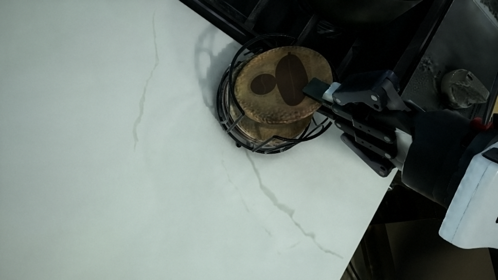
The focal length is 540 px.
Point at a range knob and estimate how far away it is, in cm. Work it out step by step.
Position in the image: (458, 85)
Edge pixels: (458, 69), (469, 106)
Span in the image = √((469 - 458)² + (106 - 69)²) = 39 px
True span ≈ 5.0 cm
Distance = focal length × true span / span in the image = 540 × 5.0 / 39 = 69.2 cm
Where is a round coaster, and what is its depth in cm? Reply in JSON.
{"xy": [257, 95], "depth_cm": 53.8}
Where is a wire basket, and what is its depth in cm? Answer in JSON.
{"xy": [232, 66], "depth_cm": 53.9}
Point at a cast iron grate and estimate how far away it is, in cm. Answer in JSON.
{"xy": [405, 63], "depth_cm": 65.8}
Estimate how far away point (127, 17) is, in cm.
60.6
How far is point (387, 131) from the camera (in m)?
0.457
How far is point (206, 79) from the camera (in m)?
0.616
